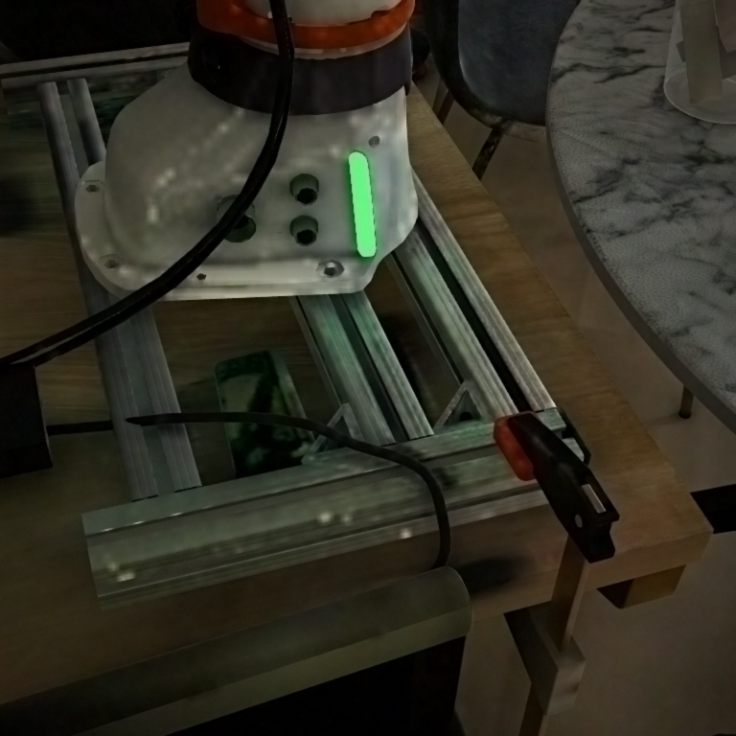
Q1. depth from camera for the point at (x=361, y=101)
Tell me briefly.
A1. Roughly 0.641 m.

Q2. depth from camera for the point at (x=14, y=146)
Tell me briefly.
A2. Roughly 0.873 m.

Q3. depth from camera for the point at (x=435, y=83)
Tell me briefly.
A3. Roughly 2.306 m.

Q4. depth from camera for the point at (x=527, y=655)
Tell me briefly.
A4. Roughly 0.655 m.

